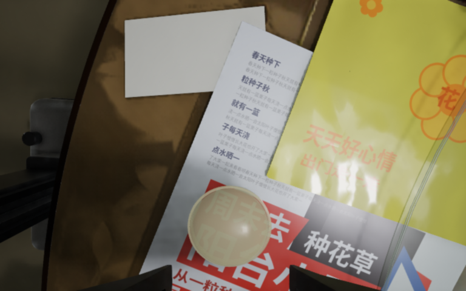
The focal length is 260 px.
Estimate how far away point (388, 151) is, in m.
0.18
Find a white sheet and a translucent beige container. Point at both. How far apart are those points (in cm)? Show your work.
White sheet: pixel (158, 69), depth: about 17.6 cm
Translucent beige container: pixel (236, 236), depth: about 16.6 cm
Gap in the image plane: about 12.0 cm
Depth gap = 17.6 - 16.6 = 1.0 cm
Total distance = sqrt(gap in the image plane^2 + depth gap^2) = sqrt(12.0^2 + 1.0^2) = 12.0 cm
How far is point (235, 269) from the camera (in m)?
0.19
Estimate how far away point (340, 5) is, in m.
0.17
